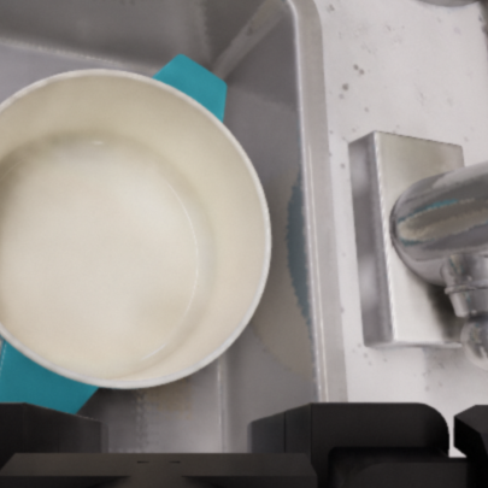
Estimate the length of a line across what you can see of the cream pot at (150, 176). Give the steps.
True span ≈ 12.6 cm
Opposite edges: (70, 71), (149, 386)
Span in the image = sqrt((149 - 70)^2 + (386 - 71)^2) = 325 px
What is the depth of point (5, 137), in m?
0.24
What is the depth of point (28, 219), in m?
0.27
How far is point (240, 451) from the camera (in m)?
0.27
